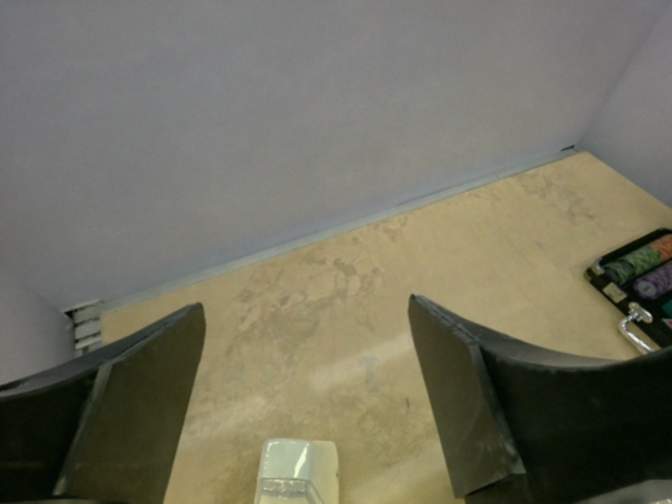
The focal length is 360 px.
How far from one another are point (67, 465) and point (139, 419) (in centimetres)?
2.4

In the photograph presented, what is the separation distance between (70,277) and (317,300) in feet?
1.236

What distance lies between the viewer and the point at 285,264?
25.08 inches

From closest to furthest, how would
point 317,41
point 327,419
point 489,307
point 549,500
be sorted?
point 549,500 < point 317,41 < point 327,419 < point 489,307

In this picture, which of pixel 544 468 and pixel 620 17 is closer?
pixel 544 468

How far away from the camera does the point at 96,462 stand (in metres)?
0.080

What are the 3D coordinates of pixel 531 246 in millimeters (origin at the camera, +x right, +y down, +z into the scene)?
(374, -11, 679)

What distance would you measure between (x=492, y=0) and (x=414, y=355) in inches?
20.83

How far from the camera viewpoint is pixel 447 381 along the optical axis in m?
0.109

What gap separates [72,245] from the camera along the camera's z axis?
0.500 metres

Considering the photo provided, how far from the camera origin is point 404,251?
2.174 feet

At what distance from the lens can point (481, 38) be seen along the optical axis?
0.548 meters

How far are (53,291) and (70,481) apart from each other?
0.602m

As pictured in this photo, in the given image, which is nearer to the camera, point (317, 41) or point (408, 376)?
point (317, 41)

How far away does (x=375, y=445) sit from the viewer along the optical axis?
0.459m

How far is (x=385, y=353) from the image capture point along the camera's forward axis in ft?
1.764

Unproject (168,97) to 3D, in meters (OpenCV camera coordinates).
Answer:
(-0.197, -0.182, 0.417)
